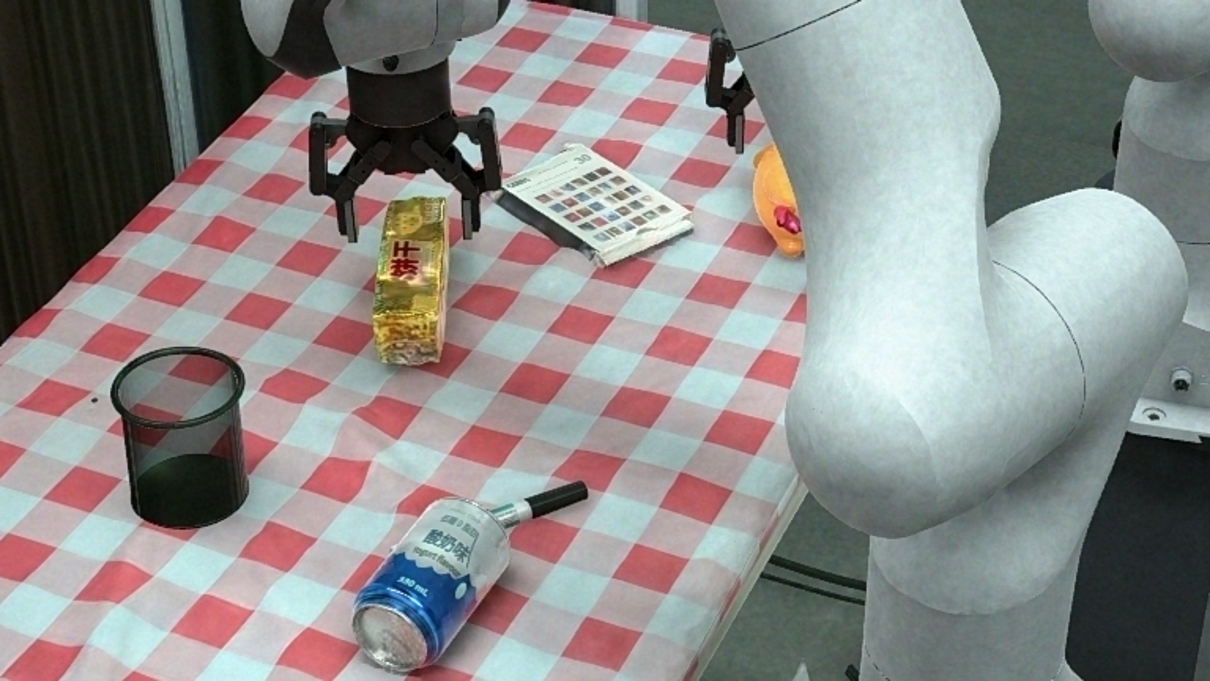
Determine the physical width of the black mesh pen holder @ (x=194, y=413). 8 centimeters
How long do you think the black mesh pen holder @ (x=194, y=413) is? 13 centimeters
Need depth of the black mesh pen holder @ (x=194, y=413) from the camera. 164 centimeters
